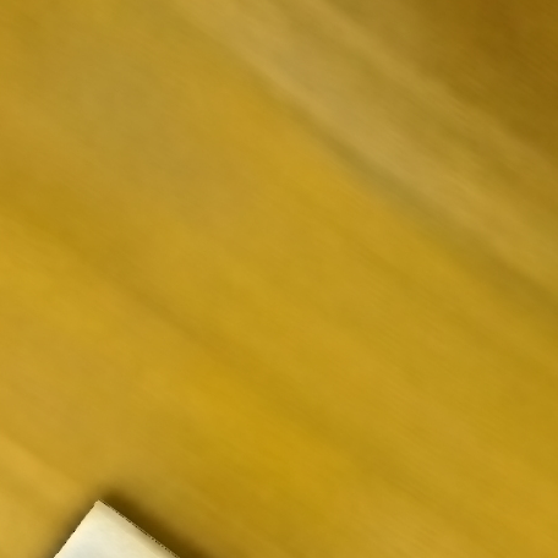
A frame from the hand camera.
Operator: So how far away from us is pixel column 551, row 368 in this picture? Measure in m.
Robot: 0.194 m.
Operator: Depth to pixel column 89, row 140, please. Measure in m.
Robot: 0.187 m.
Operator: Give me the depth of pixel column 458, row 372. Measure in m.
Robot: 0.194 m.
Operator: I'd like the distance from the camera to pixel column 290, row 542. Measure in m.
Robot: 0.195 m.
Operator: What distance separates pixel column 184, row 60 from the camera? Measure in m.
Robot: 0.186 m.
Operator: How far back from the lens is pixel column 215, row 231? Measure in m.
Robot: 0.189 m.
Operator: Pixel column 54, row 425: more than 0.09 m from the lens or not?
Robot: Yes.
